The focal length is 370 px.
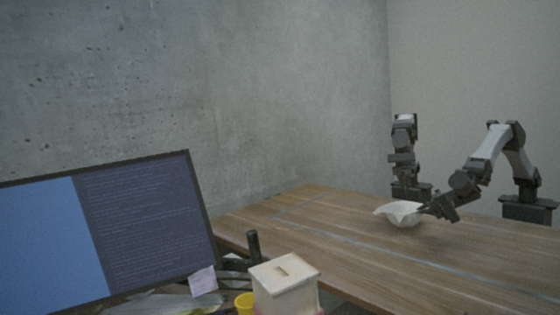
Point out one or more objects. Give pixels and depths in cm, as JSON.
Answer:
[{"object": "wooden box", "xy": [286, 279], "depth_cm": 90.6}, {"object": "white cloth", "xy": [395, 209], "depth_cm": 136.2}]

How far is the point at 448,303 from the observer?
0.900 metres

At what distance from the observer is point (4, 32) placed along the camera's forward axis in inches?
44.31

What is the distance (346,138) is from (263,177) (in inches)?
27.12

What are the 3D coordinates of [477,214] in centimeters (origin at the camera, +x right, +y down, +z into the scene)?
(75.4, 21.9, 140.2)

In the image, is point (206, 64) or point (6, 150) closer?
point (6, 150)

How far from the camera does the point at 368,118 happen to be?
7.934 ft

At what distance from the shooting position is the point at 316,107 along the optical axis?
6.808ft

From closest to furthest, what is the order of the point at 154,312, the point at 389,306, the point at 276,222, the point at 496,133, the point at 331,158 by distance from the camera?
the point at 389,306
the point at 154,312
the point at 496,133
the point at 276,222
the point at 331,158

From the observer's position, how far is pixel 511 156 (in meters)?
1.335

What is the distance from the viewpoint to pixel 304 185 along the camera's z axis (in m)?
2.028

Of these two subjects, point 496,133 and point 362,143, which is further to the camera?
point 362,143

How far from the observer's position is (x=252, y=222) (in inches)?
61.62

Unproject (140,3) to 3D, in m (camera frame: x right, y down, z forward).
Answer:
(-0.528, -0.584, 1.388)

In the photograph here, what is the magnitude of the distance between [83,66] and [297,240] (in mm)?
973

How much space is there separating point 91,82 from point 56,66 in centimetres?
11.5

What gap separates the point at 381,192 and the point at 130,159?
1.971 meters

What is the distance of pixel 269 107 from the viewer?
184.9 centimetres
